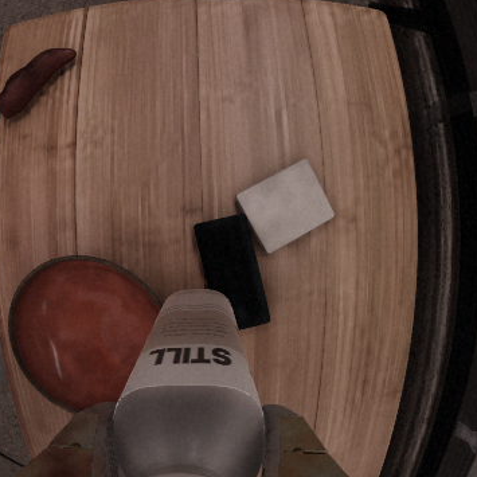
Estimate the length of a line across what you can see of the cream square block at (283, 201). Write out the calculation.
Real span ≈ 7.7 cm
Edge pixels: (270, 177), (302, 235)
Apparent span = √((302 - 270)² + (235 - 177)²) = 66 px
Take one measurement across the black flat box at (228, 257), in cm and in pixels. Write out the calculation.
Real span ≈ 13.1 cm
Edge pixels: (219, 217), (245, 328)
Apparent span = √((245 - 219)² + (328 - 217)²) = 114 px
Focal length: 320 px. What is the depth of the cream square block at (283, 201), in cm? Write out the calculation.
Distance = focal length × real span / apparent span = 320 × 7.7 / 66 = 37.3 cm
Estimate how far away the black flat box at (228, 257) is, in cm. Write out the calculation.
Distance = focal length × real span / apparent span = 320 × 13.1 / 114 = 36.8 cm
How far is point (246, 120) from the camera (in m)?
0.38
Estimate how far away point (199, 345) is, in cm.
13.4
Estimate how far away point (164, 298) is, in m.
0.38
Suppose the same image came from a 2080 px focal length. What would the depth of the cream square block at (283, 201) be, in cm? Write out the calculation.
Distance = focal length × real span / apparent span = 2080 × 7.7 / 66 = 242.7 cm
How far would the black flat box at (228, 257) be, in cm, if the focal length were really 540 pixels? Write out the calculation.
Distance = focal length × real span / apparent span = 540 × 13.1 / 114 = 62.1 cm
